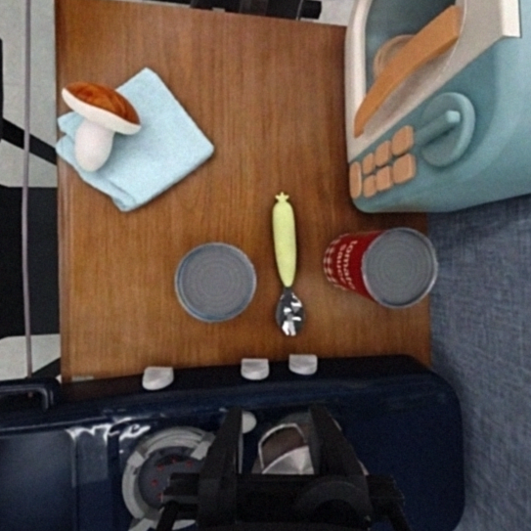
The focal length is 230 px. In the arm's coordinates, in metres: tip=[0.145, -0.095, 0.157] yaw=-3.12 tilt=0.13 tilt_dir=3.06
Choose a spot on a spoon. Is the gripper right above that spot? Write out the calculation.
Spoon: pixel (286, 311)
Where the gripper would land: (258, 348)
Gap right in the image ≈ 0.031 m
Gap up in the image ≈ 0.040 m
Image right, in the arm's axes = (cos(yaw), sin(yaw)) = (cos(-3.12), sin(-3.12)) = (-1.000, -0.022)
Image up, in the arm's axes = (-sin(yaw), cos(yaw)) = (0.022, -1.000)
Move = gap right · image right + gap up · image up = 0.031 · (-1.000, -0.022) + 0.040 · (0.022, -1.000) = (-0.030, -0.041) m
Target = tip + move = (0.145, -0.095) + (-0.030, -0.041) = (0.115, -0.136) m
Distance to move = √((-0.030)² + (-0.041)²) = 0.051 m
Lined up (within 0.02 m)? 0.051 ≥ 0.02, so no
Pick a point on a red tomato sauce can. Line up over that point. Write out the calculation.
Red tomato sauce can: pixel (401, 269)
Where the gripper would land: (258, 348)
Gap right in the image ≈ 0.111 m
Gap up in the image ≈ 0.092 m
Image right, in the arm's axes = (cos(yaw), sin(yaw)) = (cos(-3.12), sin(-3.12)) = (-1.000, -0.022)
Image up, in the arm's axes = (-sin(yaw), cos(yaw)) = (0.022, -1.000)
Move = gap right · image right + gap up · image up = 0.111 · (-1.000, -0.022) + 0.092 · (0.022, -1.000) = (-0.109, -0.094) m
Target = tip + move = (0.145, -0.095) + (-0.109, -0.094) = (0.036, -0.189) m
Distance to move = √((-0.109)² + (-0.094)²) = 0.144 m
Already lined up (within 0.02 m)? 0.144 ≥ 0.02, so no
